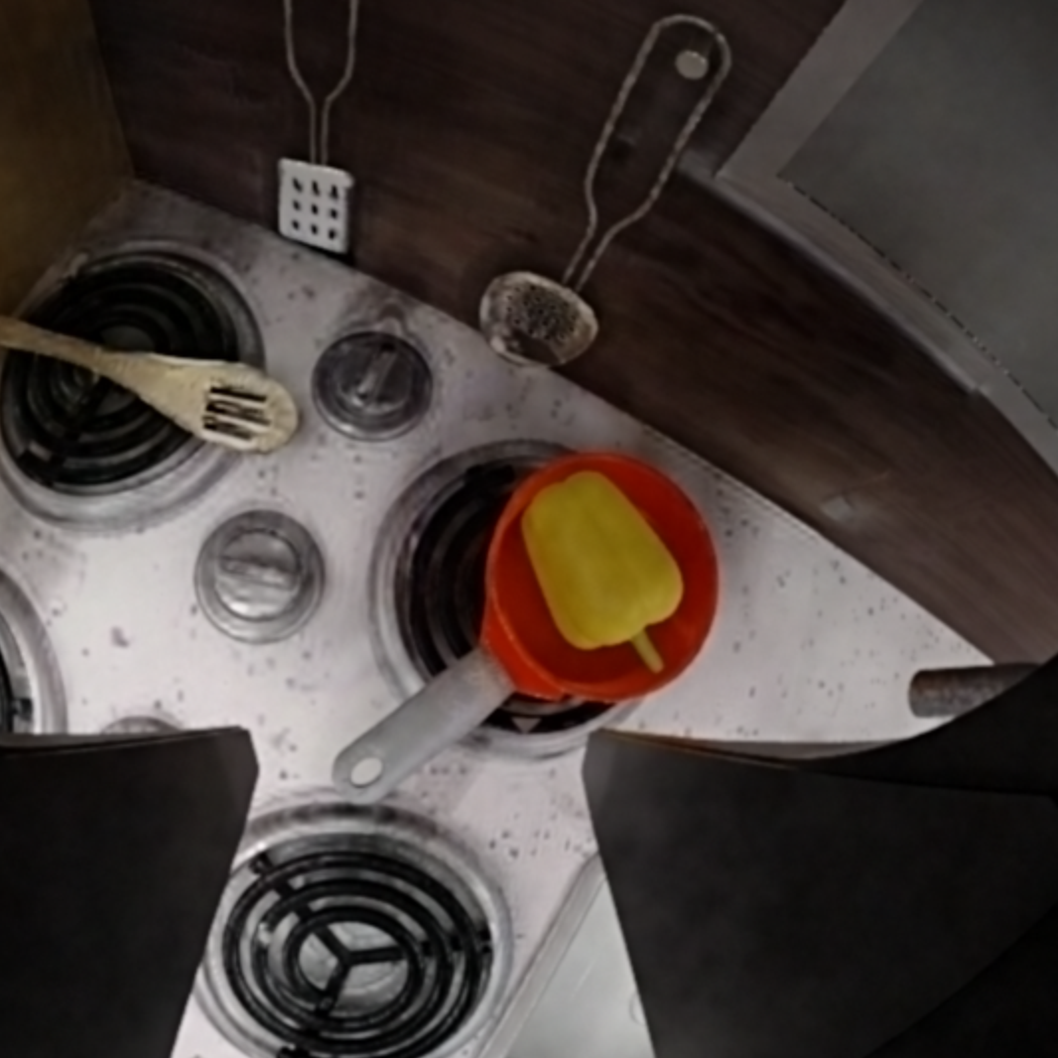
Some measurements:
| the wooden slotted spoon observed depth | 23.4cm |
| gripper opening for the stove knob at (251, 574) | 3.5cm |
